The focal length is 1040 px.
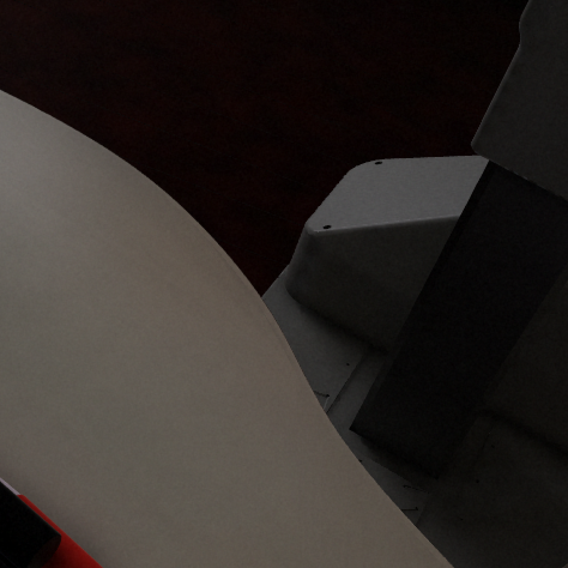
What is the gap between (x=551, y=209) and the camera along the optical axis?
97.3 centimetres

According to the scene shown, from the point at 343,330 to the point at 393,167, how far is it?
0.782ft

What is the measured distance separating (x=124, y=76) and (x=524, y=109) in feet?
4.327

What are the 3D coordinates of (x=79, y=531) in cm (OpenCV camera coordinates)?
(-7.1, 8.6, 35.6)

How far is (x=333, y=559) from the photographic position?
1.233 feet

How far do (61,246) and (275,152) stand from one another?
5.306ft

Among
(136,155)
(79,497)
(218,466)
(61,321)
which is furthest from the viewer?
(136,155)

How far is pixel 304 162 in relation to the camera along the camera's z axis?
2.054 metres

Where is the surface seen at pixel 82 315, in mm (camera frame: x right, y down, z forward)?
(-83, 13, 426)

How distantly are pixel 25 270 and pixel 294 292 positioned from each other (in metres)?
0.954

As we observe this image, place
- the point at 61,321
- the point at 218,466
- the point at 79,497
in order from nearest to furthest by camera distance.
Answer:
the point at 79,497
the point at 218,466
the point at 61,321

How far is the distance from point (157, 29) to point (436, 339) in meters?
1.354

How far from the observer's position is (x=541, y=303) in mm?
1035

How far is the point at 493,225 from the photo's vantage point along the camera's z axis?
1011 millimetres

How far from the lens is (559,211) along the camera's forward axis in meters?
0.971

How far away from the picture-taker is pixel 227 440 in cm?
40.1

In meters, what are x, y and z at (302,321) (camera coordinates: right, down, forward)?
(0.024, 0.050, 1.362)

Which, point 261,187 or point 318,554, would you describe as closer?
point 318,554

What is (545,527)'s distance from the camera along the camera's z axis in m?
1.226

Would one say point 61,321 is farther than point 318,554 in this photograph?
Yes

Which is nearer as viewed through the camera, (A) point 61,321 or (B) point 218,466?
(B) point 218,466

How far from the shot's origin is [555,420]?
130.1 cm

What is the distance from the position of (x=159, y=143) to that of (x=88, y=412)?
5.303 ft
